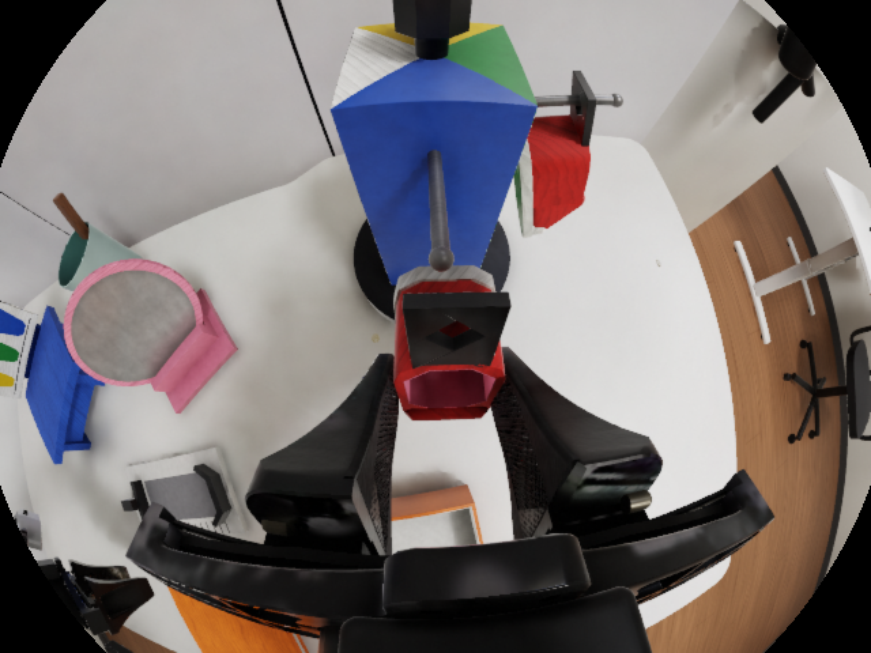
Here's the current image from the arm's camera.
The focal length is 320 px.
How far forward of the tool tip is the multicoloured prism at (467, 129), along the tool axis? [inches]
Answer:
0.5 in
Before grasping the utensil at (85, 237), should you move the gripper right?
a) No b) Yes
Answer:
a) No
Move the end effector until it points at the mirror at (129, 294) — how far in each direction, sideways and vertical?
a) 9.2 in right, then 0.6 in up b) 9.2 in left, then 0.6 in up
Answer:
b) 9.2 in left, then 0.6 in up
What is the projected distance from the fingertips to the mirror at (129, 294) along the approach direction?
a) 2.4 in b) 1.3 in
Answer:
a) 2.4 in
the move, not forward, that aims the claw at the multicoloured prism at (467, 129)?
a) 0.3 in right, then 3.4 in down b) 0.3 in right, then 3.4 in up
Answer:
b) 0.3 in right, then 3.4 in up
lateral offset of the pink stand at (207, 361) from the gripper fingers?
a) 8.4 in right b) 8.4 in left
Answer:
b) 8.4 in left
